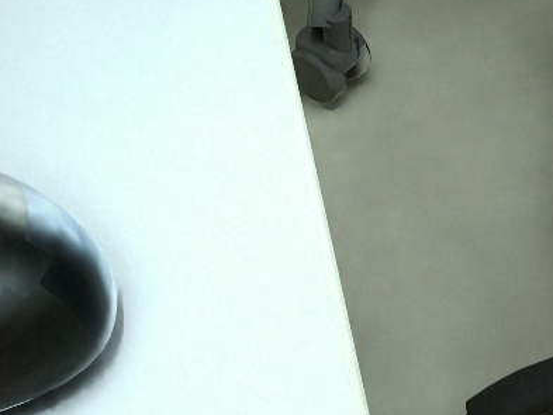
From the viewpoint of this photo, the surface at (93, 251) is 32.1cm away.
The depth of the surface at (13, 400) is 31.3cm.
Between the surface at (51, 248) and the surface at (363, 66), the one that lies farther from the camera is the surface at (363, 66).
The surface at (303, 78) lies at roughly 128.8cm from the camera.
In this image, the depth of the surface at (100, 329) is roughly 31.9cm.
